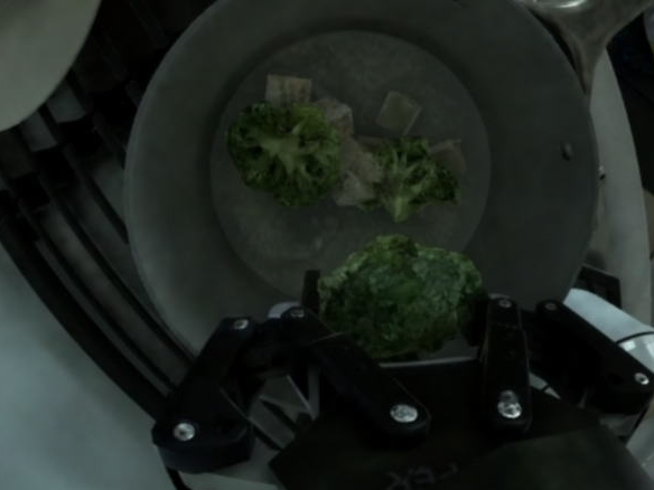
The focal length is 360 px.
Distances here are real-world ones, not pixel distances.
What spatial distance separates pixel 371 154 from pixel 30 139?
325mm

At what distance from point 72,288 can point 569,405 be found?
381mm

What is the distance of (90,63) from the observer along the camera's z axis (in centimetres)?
24.3

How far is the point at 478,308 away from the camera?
0.129 metres

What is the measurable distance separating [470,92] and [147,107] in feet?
0.592

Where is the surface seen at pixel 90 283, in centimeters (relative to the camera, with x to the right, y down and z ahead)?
(-22.8, 3.6, 29.4)

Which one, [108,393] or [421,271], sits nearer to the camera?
[421,271]

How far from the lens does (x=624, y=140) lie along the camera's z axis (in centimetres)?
27.4

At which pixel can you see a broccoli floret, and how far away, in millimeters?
[269, 149], 177 millimeters

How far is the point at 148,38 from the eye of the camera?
0.794 feet

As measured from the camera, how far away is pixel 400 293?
0.409ft

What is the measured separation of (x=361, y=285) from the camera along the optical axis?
5.22 inches

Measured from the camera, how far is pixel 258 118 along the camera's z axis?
178 millimetres

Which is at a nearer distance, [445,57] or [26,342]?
[445,57]

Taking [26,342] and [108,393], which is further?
[108,393]

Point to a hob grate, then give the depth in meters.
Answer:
(47, 282), 0.244 meters

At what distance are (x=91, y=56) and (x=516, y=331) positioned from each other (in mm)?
359

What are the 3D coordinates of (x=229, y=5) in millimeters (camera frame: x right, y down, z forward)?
(-33, -80, 99)

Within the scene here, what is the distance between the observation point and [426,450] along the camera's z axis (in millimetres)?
66
